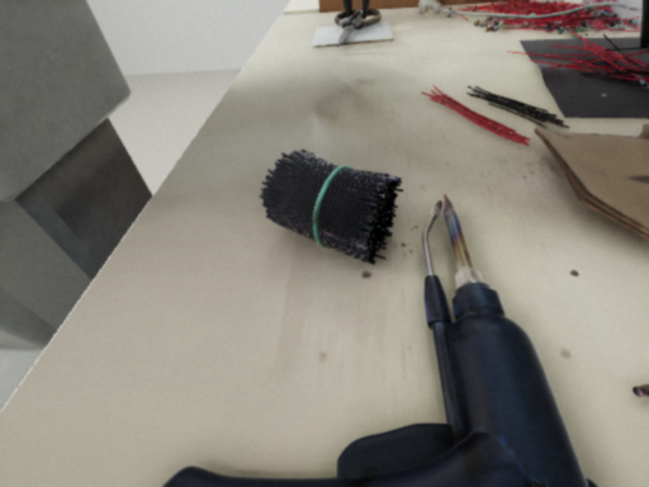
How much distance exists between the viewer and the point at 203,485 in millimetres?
103

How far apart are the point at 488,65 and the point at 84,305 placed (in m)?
0.434

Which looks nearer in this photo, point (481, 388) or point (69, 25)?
point (481, 388)

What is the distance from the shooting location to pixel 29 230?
253mm

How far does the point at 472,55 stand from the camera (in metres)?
0.395

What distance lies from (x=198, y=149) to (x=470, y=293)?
0.252m

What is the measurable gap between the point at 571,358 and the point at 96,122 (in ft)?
1.144

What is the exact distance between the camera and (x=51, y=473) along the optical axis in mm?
126

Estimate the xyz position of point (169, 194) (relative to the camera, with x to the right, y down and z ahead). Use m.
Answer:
(-0.116, -0.036, 0.246)

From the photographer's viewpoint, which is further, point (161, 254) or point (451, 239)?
point (161, 254)

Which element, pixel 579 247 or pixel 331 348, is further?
pixel 579 247

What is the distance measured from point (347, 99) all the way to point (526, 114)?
163mm

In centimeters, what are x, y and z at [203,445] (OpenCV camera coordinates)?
(-4.7, 7.8, 12.8)

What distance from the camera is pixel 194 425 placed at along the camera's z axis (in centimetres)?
13.4

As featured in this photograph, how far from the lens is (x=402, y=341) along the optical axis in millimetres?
151

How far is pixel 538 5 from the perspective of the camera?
497mm

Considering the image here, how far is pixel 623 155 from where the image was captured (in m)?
0.215
